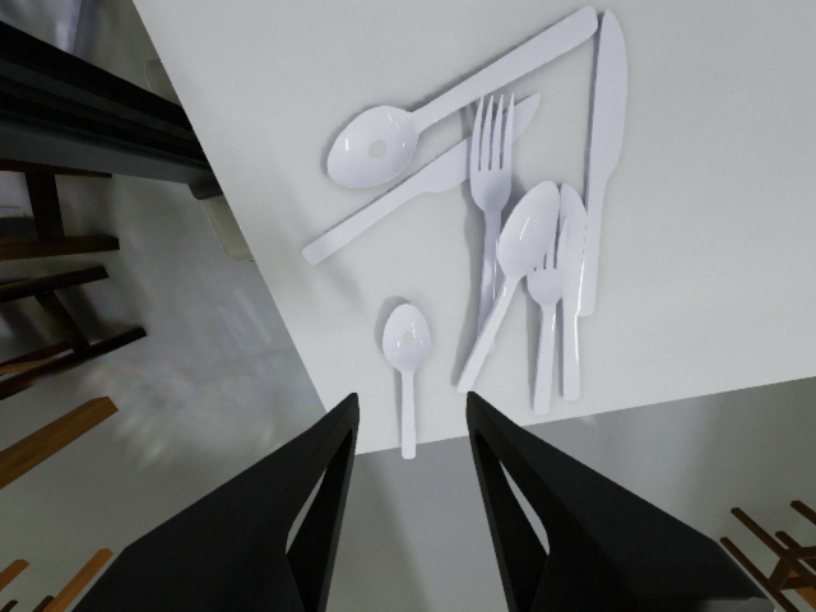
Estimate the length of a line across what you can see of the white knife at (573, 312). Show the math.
Real span ≈ 15.3 cm
Endpoints: (573, 188), (573, 399)
Apparent span = 399 − 188 = 211 px
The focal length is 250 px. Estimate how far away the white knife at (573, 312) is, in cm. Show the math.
Depth = focal length × real span / apparent span = 250 × 15.3 / 211 = 18.1 cm
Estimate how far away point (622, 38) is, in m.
0.121
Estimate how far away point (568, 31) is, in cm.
11.8
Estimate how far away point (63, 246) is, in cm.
72.7
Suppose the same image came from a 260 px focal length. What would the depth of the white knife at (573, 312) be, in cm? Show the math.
Depth = focal length × real span / apparent span = 260 × 15.3 / 211 = 18.9 cm
